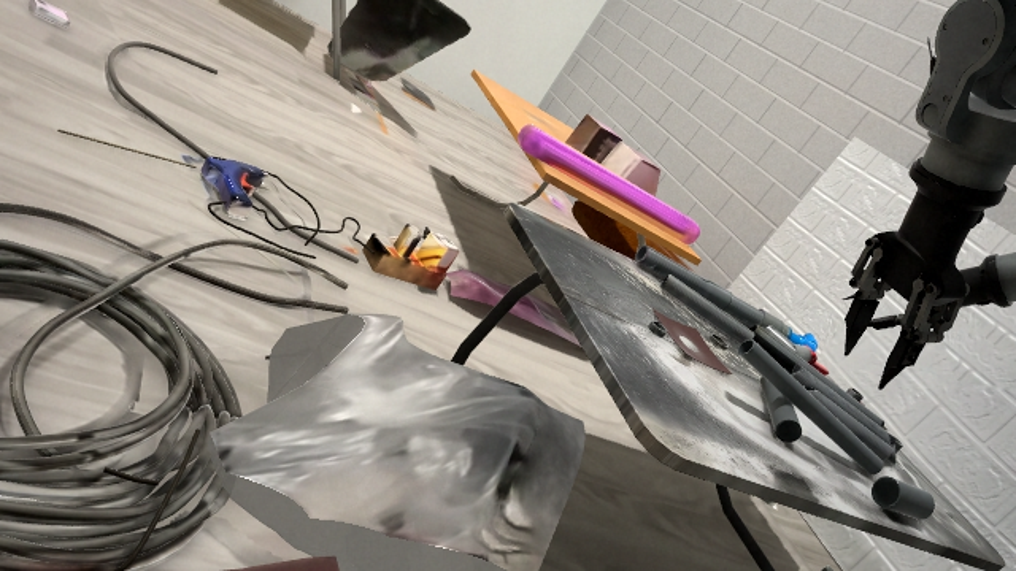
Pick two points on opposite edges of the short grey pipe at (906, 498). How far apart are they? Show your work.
Real size ~ 7.3 cm
Edges: (872, 486), (934, 509)
Size in pixels = sqrt((934 - 872)**2 + (509 - 486)**2) = 66 px
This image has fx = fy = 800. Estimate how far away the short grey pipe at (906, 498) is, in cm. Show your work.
Depth = focal length * real size / size in pixels = 800 * 7.3 / 66 = 88.5 cm
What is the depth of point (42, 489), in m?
0.579
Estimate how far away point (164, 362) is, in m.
0.780
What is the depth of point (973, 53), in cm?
56.6
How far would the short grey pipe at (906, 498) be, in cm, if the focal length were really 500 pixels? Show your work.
Depth = focal length * real size / size in pixels = 500 * 7.3 / 66 = 55.3 cm
